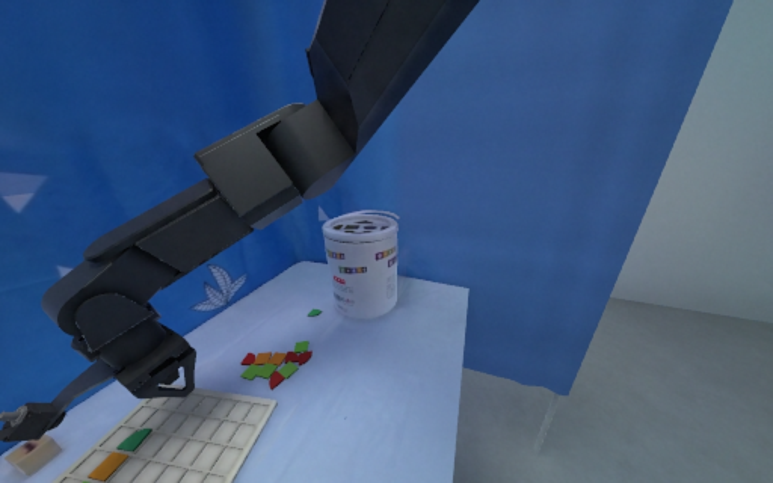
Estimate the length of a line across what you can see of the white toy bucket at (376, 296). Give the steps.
Physical span ≈ 15.7 cm
Edges: (330, 276), (396, 275)
Span in the image = √((396 − 330)² + (276 − 275)²) = 66 px
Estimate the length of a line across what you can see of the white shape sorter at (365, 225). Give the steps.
Physical span ≈ 17.5 cm
Edges: (323, 230), (396, 222)
Span in the image = √((396 − 323)² + (230 − 222)²) = 73 px
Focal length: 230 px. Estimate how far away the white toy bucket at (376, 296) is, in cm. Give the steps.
Distance from the camera = focal length × physical span ÷ span in the image = 230 × 15.7 ÷ 66 = 54.7 cm
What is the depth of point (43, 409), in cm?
24.1
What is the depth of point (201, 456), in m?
0.311
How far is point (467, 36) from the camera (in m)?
0.487
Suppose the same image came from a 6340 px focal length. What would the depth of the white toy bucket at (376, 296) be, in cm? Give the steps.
Distance from the camera = focal length × physical span ÷ span in the image = 6340 × 15.7 ÷ 66 = 1508.2 cm
